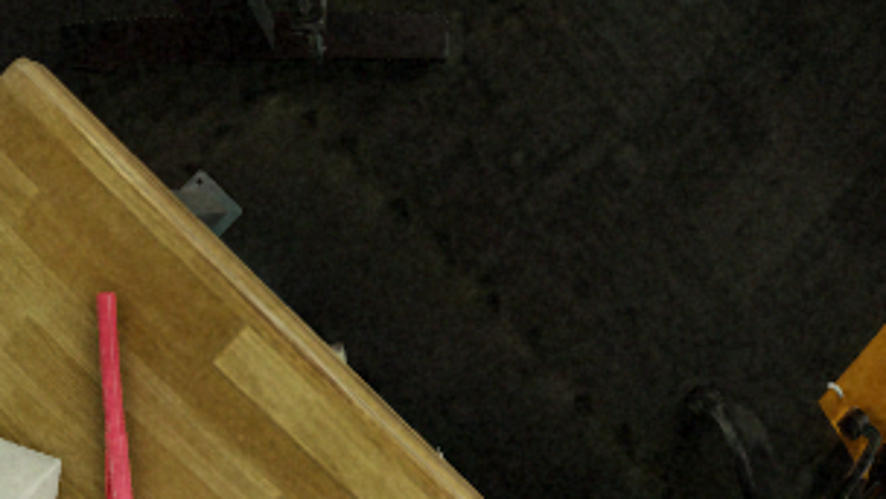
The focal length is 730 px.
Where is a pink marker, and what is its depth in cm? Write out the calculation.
Pixel: (106, 328)
Endpoints: (105, 292), (115, 437)
Apparent size = sqrt((115 - 105)**2 + (437 - 292)**2) = 145 px
Actual size ~ 7.7 cm
Depth = focal length * actual size / apparent size = 730 * 7.7 / 145 = 38.8 cm
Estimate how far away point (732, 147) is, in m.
1.083
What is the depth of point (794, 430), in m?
1.174
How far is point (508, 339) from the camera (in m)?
1.143
